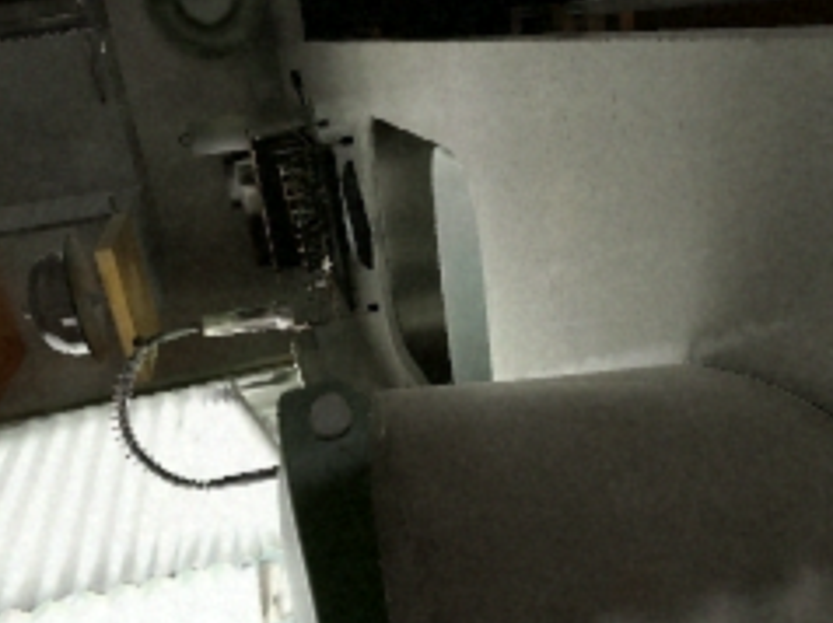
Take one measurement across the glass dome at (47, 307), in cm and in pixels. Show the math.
True size ~ 20.5 cm
Edge pixels: (36, 259), (58, 349)
Size in pixels = sqrt((58 - 36)**2 + (349 - 259)**2) = 93 px
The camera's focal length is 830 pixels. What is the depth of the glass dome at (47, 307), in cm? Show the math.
Distance from the camera = focal length * true size / size in pixels = 830 * 20.5 / 93 = 183.0 cm
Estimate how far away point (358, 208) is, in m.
1.493
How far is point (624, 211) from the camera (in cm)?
48.0
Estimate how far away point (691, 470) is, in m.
0.292
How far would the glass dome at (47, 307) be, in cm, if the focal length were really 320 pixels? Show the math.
Distance from the camera = focal length * true size / size in pixels = 320 * 20.5 / 93 = 70.5 cm
